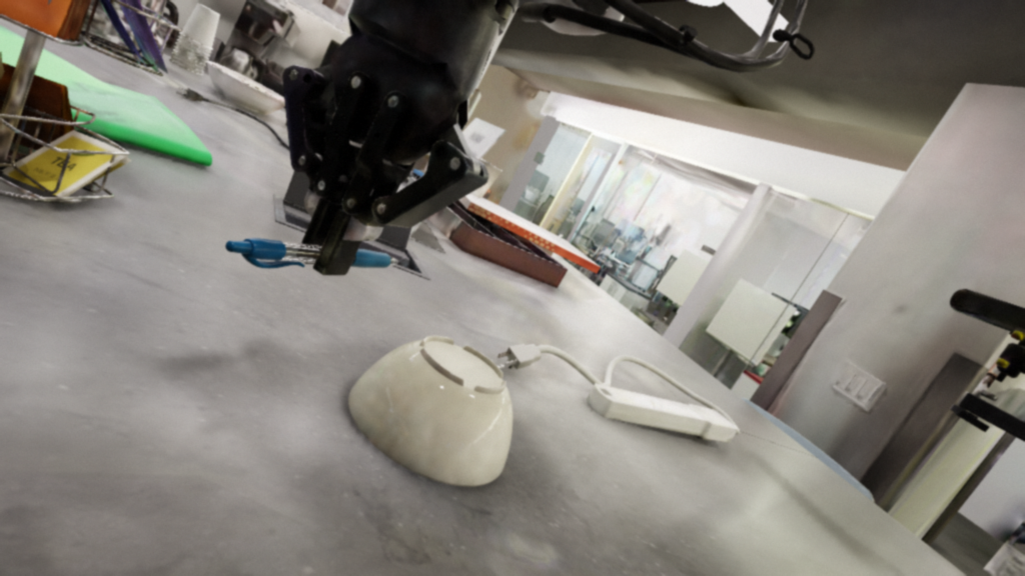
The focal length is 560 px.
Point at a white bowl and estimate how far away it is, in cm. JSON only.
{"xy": [428, 419], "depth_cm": 37.5}
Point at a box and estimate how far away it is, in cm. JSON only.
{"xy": [580, 259], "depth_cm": 152.2}
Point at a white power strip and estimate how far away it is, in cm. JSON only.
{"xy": [604, 396], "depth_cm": 66.1}
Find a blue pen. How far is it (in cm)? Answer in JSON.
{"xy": [253, 250], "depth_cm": 26.6}
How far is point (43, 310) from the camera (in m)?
0.334
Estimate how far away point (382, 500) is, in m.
0.333
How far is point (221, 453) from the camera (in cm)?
30.2
